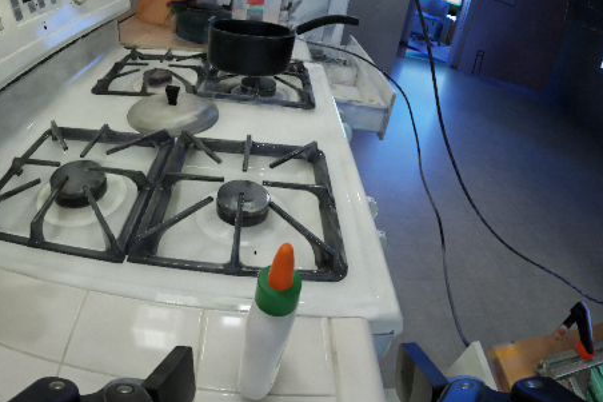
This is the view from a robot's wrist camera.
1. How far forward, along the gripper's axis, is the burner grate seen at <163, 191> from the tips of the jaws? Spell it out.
three hundred nine millimetres
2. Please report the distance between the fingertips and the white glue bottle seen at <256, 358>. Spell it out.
eighty-five millimetres
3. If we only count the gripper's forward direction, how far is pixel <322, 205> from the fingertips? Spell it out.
three hundred thirty-six millimetres
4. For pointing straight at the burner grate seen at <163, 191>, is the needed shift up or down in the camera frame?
up
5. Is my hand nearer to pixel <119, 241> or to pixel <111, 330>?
pixel <111, 330>
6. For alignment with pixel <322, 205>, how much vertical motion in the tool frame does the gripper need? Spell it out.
fifty-six millimetres up
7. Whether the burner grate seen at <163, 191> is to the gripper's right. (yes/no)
no
